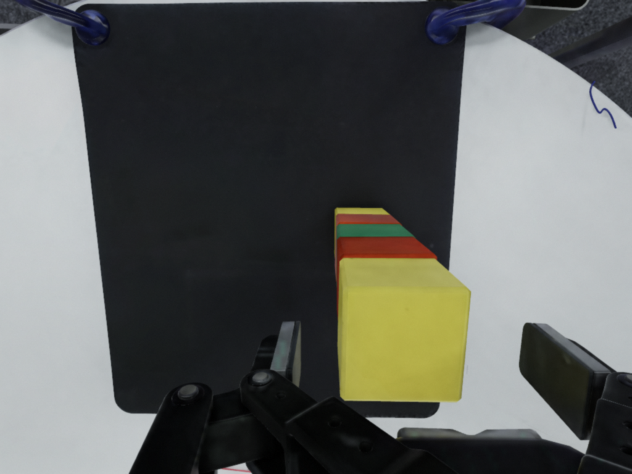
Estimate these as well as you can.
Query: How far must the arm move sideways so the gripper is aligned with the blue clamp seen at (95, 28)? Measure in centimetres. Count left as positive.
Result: 24.5
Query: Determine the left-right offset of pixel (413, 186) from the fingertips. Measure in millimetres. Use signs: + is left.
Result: -55
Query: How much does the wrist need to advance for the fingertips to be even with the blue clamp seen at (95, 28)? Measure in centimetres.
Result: 22.9
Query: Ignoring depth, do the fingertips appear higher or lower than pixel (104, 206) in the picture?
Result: Lower
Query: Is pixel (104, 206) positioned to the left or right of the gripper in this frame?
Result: left
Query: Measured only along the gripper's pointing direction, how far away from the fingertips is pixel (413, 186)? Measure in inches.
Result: 9.5
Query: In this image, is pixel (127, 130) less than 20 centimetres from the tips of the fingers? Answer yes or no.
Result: No
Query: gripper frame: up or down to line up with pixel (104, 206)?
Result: up
